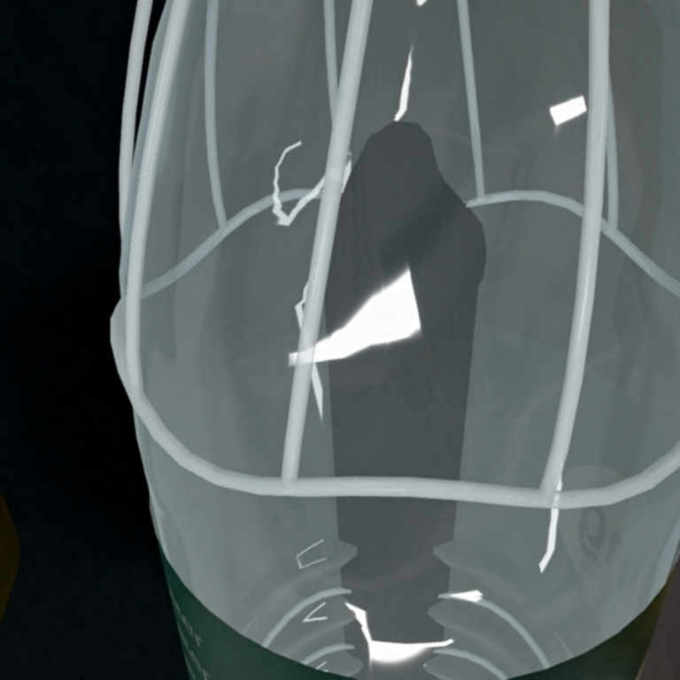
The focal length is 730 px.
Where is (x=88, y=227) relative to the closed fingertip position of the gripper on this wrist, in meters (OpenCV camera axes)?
(-0.038, -0.039, 0.007)

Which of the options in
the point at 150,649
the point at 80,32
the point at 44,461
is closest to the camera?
the point at 80,32

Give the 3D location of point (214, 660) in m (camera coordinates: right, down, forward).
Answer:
(-0.013, 0.032, 0.073)

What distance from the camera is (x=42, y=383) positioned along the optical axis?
0.12 meters

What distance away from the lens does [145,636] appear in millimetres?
154

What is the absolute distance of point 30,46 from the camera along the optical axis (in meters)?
0.09

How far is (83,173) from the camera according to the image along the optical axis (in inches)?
3.89

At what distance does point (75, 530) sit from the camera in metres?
0.14

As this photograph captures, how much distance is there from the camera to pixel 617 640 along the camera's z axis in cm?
6.6

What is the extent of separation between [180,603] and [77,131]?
0.201 feet

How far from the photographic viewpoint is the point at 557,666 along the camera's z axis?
63 mm

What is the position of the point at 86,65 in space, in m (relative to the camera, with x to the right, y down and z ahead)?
(-0.032, -0.034, 0.091)

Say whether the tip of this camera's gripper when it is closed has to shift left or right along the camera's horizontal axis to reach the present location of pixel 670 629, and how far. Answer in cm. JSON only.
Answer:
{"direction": "right", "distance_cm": 40.1}

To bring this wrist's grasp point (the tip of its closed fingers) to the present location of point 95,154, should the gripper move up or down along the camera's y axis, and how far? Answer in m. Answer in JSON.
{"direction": "up", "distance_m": 0.048}

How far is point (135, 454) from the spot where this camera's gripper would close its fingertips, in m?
0.05

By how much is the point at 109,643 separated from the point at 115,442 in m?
0.06

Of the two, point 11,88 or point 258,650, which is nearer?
point 258,650

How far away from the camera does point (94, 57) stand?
0.297 feet

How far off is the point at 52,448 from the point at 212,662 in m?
0.07

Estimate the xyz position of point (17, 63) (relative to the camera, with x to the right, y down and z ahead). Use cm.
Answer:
(-4.1, -3.5, 9.1)

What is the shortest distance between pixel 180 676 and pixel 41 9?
0.14 metres

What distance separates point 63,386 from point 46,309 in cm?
1.5

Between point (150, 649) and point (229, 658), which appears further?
point (150, 649)

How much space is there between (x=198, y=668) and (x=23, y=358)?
6.0 centimetres

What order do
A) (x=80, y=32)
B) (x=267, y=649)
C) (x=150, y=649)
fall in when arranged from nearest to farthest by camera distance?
(x=267, y=649)
(x=80, y=32)
(x=150, y=649)

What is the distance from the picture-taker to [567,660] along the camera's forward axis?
0.206 ft

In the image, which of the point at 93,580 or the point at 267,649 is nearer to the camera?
the point at 267,649
